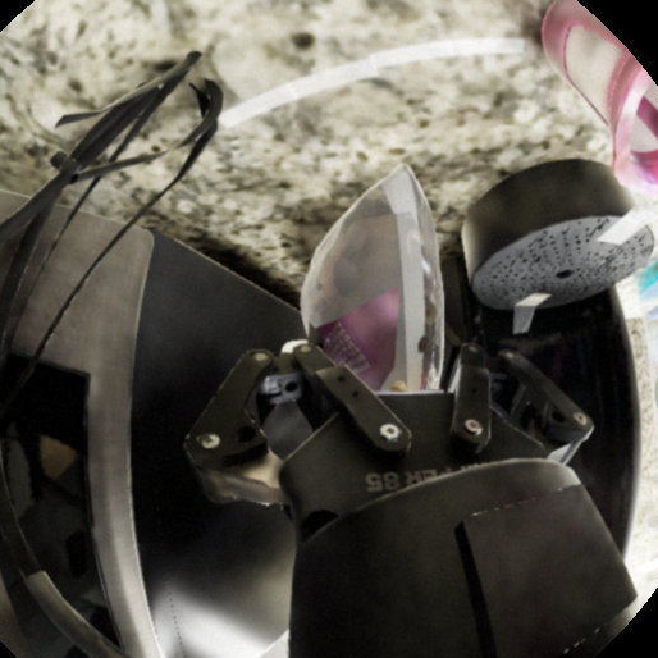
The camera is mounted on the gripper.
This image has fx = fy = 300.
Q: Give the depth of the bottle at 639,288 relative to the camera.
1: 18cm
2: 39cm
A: 1
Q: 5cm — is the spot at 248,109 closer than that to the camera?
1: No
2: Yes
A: 1
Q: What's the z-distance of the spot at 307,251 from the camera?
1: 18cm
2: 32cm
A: 1
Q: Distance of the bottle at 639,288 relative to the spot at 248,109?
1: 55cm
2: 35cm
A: 2
